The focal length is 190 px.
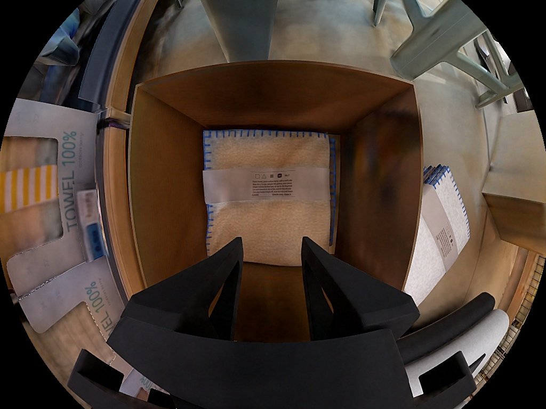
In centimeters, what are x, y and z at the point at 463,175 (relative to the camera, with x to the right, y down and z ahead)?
(43.2, -6.6, 27.7)

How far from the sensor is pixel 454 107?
0.26m

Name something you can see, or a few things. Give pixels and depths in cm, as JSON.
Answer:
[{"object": "light green plastic stool", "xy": [418, 51], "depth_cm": 17.9}]

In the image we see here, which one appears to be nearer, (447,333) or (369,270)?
(369,270)

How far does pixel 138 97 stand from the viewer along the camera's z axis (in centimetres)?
10.4

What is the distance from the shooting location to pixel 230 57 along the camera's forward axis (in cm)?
24.7

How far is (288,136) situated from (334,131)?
0.259 feet

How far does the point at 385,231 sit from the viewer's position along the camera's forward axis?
14.8 cm

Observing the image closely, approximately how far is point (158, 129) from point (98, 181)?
0.482 ft

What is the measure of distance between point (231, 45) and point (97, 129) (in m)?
0.23

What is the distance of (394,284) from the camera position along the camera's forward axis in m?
0.12

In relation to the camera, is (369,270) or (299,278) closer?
(369,270)

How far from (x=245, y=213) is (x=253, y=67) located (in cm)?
18.2

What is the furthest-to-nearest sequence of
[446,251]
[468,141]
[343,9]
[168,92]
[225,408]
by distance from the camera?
1. [468,141]
2. [343,9]
3. [446,251]
4. [168,92]
5. [225,408]

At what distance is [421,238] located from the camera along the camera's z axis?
0.711 feet

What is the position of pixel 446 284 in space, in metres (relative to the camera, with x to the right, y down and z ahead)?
(0.440, 0.204, 0.315)

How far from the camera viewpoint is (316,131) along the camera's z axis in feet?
0.89

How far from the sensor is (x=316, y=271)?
0.250 ft
